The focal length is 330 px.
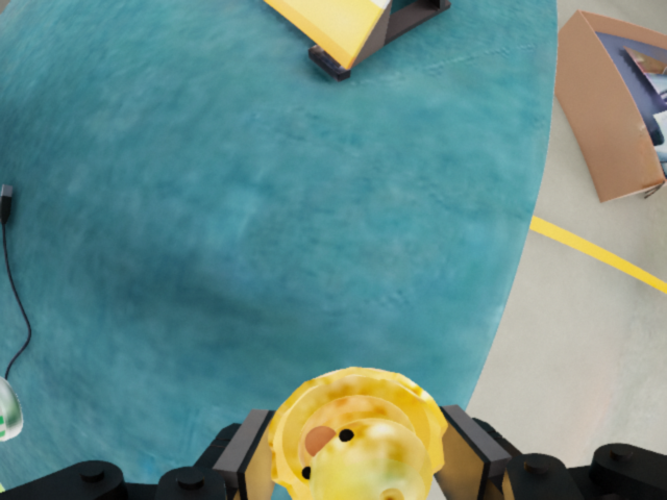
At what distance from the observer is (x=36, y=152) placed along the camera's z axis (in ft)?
0.641

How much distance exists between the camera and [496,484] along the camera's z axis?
4.7cm

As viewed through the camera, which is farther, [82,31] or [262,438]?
[82,31]

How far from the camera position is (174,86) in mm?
197

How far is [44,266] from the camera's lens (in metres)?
0.187

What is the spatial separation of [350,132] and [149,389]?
0.684 feet

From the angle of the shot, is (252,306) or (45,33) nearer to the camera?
(252,306)

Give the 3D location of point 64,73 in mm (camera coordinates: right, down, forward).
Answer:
(-249, -163, 202)

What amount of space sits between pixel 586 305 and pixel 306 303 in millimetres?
1166

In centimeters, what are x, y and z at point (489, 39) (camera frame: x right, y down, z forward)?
(12.1, -16.4, 20.0)

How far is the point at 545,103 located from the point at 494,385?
943 millimetres

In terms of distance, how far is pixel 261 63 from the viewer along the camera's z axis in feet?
0.650

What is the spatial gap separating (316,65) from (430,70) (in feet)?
0.257

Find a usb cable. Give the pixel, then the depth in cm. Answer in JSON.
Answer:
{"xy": [7, 200], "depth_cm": 18.5}

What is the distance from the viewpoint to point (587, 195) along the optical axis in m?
0.944

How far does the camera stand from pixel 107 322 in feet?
0.601

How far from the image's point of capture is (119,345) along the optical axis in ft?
0.596

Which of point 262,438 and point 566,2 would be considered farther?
point 566,2
